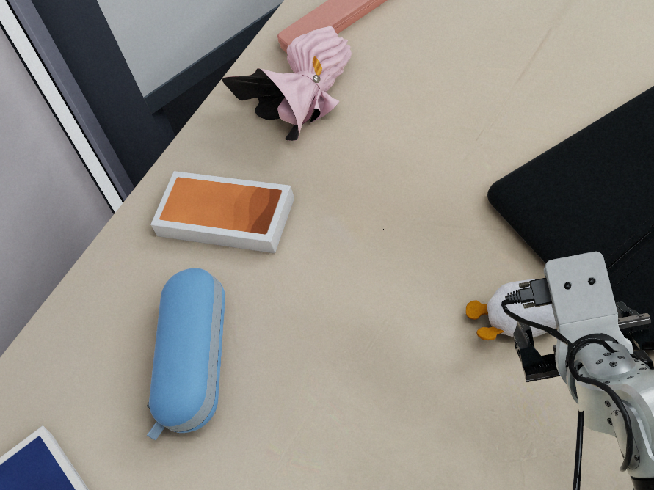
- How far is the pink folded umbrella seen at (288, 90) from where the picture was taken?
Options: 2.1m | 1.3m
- 1.3m
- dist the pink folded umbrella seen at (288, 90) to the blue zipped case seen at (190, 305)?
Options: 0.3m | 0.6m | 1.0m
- 0.3m
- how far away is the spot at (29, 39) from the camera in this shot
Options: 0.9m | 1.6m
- 1.6m
